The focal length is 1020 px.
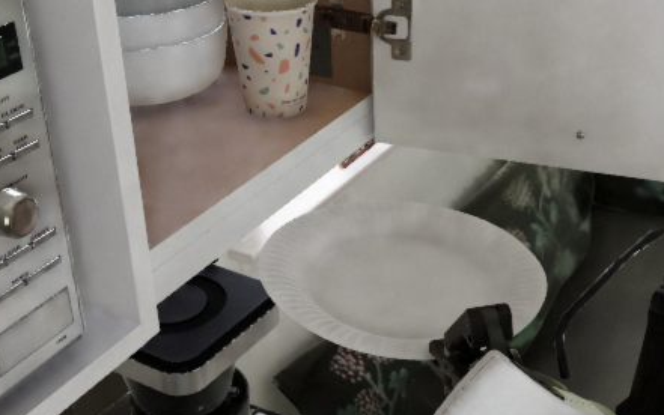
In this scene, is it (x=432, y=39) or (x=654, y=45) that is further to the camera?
(x=432, y=39)

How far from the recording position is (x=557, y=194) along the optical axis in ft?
7.69

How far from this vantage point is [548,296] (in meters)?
2.25

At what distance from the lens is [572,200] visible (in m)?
2.36

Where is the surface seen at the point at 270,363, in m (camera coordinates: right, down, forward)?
(-0.103, 0.261, 1.726)

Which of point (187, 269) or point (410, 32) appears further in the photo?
point (410, 32)

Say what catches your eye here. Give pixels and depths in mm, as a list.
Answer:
- stacked bowl (176, 30): 974 mm
- white plate (447, 263): 834 mm
- stacked bowls (166, 68): 985 mm
- speckled paper cup (288, 24): 941 mm

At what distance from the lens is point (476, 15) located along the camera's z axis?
0.95 meters

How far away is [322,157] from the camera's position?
3.227ft

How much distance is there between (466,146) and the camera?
1.02 metres

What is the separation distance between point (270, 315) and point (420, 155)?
1.04m

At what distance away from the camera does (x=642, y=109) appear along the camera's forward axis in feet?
3.08

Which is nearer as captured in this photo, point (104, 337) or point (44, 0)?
point (44, 0)

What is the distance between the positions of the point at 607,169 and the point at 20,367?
0.58 meters

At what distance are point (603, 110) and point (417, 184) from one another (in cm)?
114.6

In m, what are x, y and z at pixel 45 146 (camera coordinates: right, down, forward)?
(-0.178, -0.038, 0.650)

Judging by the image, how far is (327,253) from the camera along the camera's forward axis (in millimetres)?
842

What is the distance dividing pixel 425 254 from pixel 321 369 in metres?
0.93
